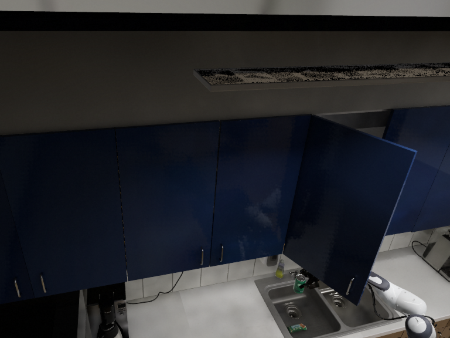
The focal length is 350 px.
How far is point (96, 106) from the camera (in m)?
1.336
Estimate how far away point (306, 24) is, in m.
1.781
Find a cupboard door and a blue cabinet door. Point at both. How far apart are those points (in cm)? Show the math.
Cupboard door: at (42, 196), depth ~ 143.2 cm
Blue cabinet door: at (344, 162), depth ~ 154.0 cm
Difference in the image plane ~ 127.9 cm
Depth difference = 154.0 - 143.2 = 10.8 cm
Distance = sqrt(difference in the image plane**2 + depth difference**2) = sqrt(127.9**2 + 10.8**2) = 128.4 cm
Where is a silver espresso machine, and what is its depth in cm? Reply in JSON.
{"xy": [443, 252], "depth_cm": 265.1}
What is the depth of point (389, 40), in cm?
154.2
